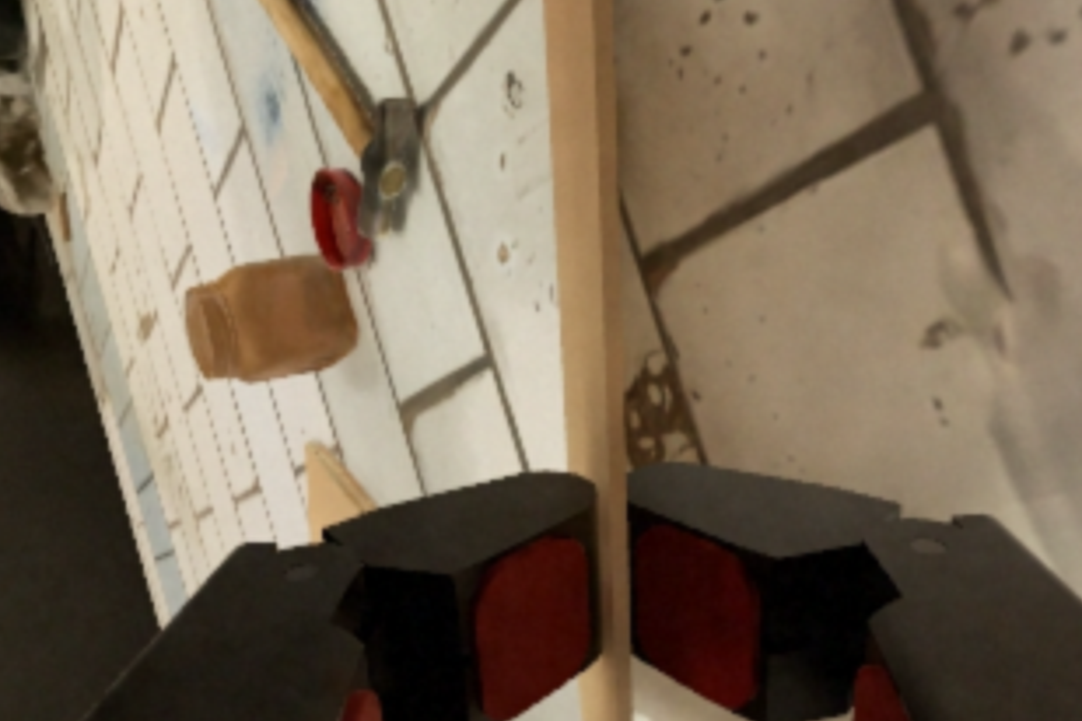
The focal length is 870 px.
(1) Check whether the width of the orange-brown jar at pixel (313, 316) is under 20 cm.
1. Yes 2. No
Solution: 1
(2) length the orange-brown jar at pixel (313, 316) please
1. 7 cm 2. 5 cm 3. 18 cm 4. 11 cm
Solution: 4
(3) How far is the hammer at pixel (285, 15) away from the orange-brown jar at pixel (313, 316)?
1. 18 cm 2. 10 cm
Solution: 1
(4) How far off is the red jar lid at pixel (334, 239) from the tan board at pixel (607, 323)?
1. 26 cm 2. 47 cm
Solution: 2
